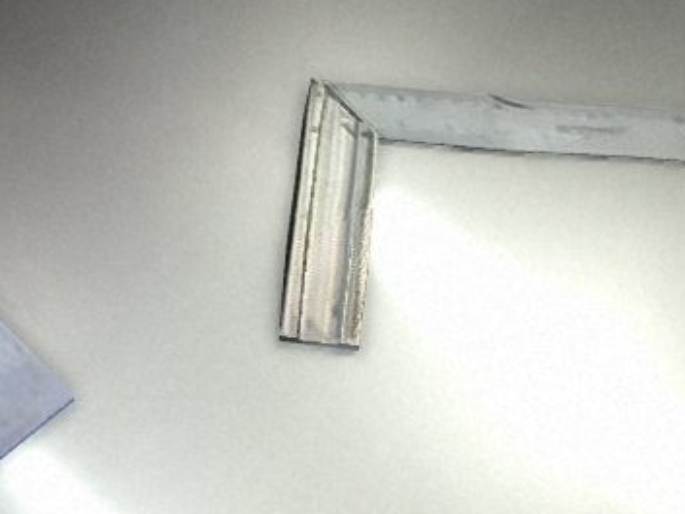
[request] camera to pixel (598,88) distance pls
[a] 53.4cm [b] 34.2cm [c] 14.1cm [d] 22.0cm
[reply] [a] 53.4cm
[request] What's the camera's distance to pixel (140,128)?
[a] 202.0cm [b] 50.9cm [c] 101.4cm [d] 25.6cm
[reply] [b] 50.9cm
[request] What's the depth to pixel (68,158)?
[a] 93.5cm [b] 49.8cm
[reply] [b] 49.8cm
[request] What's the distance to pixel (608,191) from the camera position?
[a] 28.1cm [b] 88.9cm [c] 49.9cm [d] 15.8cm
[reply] [c] 49.9cm
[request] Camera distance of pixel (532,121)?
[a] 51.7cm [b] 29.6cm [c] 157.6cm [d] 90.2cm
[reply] [a] 51.7cm
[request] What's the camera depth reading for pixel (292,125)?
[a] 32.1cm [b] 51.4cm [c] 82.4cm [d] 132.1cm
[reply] [b] 51.4cm
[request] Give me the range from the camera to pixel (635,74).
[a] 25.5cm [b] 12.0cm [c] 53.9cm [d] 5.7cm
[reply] [c] 53.9cm
